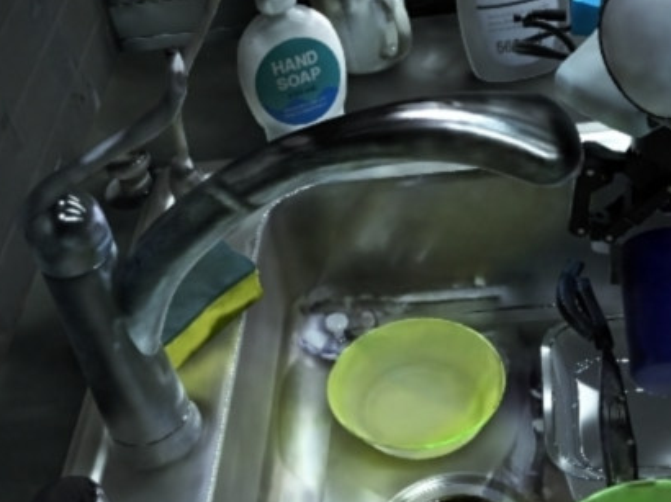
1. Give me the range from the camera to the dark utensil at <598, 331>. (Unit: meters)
It's 0.844 meters away.
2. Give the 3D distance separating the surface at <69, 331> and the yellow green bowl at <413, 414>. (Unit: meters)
Around 0.302 meters.
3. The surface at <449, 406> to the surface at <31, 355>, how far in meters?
It comes to 0.295 meters.
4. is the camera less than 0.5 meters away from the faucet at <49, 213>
no
